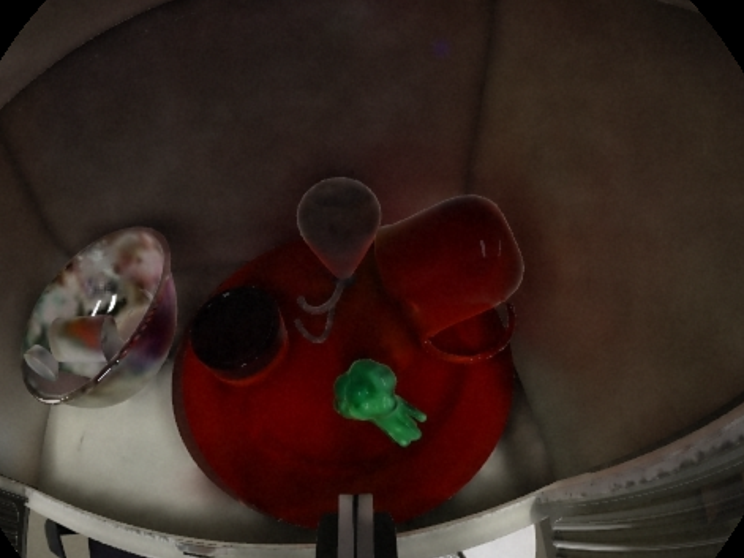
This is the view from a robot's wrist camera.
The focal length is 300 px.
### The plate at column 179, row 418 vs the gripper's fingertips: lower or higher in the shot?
In the shot, the plate at column 179, row 418 appears higher than the gripper's fingertips.

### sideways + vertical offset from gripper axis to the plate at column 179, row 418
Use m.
The gripper should go 0.134 m left and 0.040 m down.

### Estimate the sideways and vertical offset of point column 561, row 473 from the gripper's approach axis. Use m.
To center point column 561, row 473 on the tool axis, the gripper moves 0.138 m right and 0.066 m down.

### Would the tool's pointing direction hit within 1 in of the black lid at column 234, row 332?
No.

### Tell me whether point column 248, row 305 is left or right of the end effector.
For point column 248, row 305, it's left.

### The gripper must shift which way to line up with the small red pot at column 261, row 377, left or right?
Easy: left.

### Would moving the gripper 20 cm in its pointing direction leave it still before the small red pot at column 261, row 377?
No.

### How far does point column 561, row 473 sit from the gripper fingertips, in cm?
Around 16.0 cm to point column 561, row 473.

